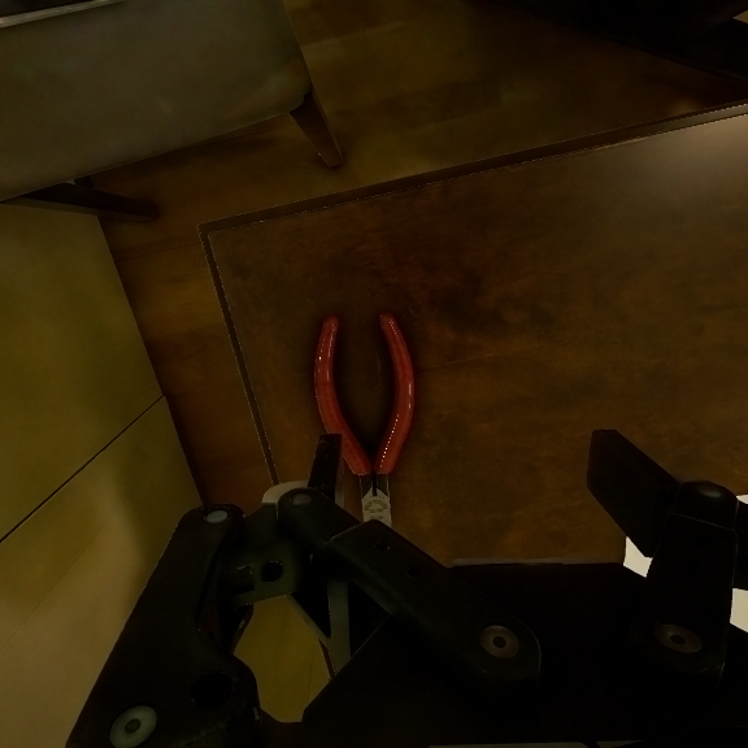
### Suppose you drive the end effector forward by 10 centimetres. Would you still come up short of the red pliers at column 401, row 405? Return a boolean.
false

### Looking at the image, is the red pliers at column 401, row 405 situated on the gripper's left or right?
From what I can see, left.

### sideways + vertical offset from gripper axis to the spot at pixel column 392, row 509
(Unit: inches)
Shift 0.7 inches to the left and 3.0 inches down.

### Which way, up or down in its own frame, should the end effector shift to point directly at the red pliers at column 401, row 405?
The gripper should go down.

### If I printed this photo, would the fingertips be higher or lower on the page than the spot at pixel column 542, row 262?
In the photo, the fingertips appear lower than the spot at pixel column 542, row 262.

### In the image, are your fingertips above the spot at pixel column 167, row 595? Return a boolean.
True.

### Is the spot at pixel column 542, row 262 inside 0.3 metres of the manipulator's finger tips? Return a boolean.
true

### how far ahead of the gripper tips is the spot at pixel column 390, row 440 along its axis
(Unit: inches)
The spot at pixel column 390, row 440 is 2.7 inches ahead.

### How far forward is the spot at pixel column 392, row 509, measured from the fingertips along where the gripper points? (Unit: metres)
0.079 metres forward.

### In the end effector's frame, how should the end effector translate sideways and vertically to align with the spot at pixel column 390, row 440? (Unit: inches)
The alignment correction needed for the spot at pixel column 390, row 440 in the end effector's frame is 0.8 inches to the left and 1.2 inches down.

